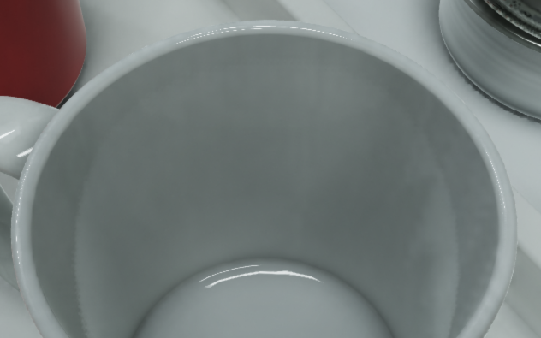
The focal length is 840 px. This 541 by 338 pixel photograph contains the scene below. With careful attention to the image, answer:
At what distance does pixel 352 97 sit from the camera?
16.8cm

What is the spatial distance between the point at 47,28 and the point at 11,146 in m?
0.095

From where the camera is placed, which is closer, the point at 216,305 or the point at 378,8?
the point at 216,305

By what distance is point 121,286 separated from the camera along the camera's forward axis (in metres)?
0.196

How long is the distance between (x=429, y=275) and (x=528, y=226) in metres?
0.051

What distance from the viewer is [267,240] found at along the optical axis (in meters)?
0.221

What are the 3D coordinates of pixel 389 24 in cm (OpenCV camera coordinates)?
(4.2, -5.1, 29.8)

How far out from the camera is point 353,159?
18.3 centimetres

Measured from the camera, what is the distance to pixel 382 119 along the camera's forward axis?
16.7cm

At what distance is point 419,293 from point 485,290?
6.2cm

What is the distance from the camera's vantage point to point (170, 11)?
293mm

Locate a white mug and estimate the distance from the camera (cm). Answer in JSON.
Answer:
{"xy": [216, 309], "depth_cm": 22.2}

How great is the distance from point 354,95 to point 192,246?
0.069 metres

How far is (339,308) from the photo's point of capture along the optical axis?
22.3cm

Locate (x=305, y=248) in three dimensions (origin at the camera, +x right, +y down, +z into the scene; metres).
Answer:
(0.009, 0.021, 0.221)

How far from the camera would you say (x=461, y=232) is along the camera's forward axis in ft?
0.516
